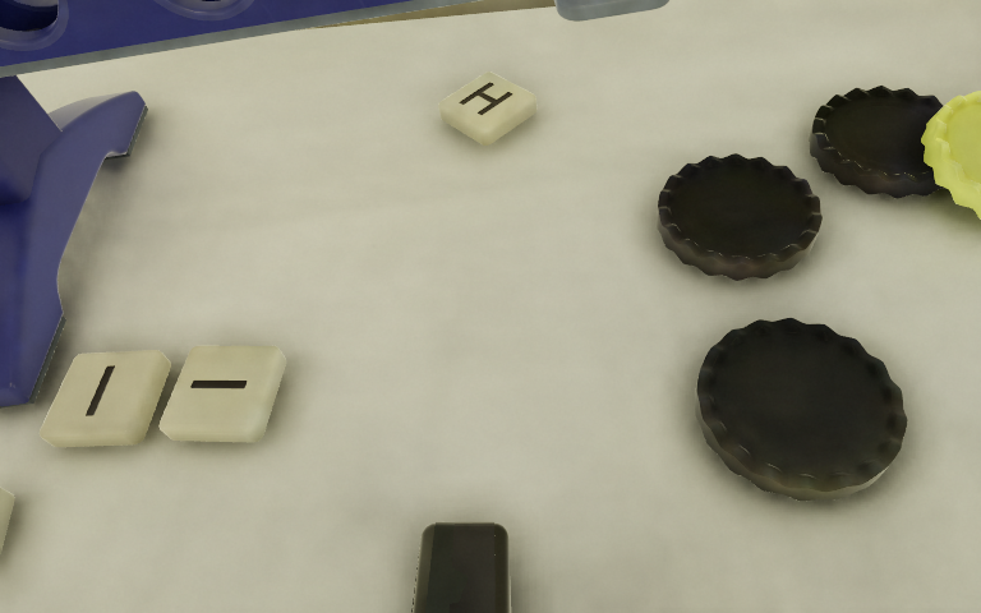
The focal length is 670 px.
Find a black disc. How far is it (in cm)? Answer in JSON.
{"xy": [730, 231], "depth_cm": 13.7}
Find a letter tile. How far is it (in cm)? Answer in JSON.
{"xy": [124, 392], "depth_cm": 13.0}
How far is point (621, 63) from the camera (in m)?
0.185
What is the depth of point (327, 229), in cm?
15.9
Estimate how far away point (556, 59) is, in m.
0.190
